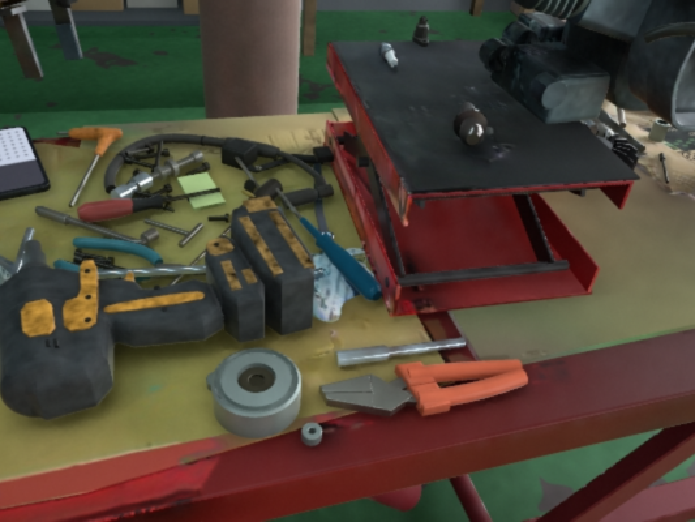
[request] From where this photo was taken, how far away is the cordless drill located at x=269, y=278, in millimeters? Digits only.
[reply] 574
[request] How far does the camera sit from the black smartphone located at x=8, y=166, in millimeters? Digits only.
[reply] 791
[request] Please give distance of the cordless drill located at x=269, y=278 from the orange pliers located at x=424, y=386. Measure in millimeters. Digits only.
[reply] 166
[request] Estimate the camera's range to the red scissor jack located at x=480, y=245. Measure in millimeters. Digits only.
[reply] 735
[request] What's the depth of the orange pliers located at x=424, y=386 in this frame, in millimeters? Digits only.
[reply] 560
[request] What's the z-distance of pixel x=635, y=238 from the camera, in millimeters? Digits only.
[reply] 781
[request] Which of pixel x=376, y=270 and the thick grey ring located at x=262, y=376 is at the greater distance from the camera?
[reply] pixel x=376, y=270
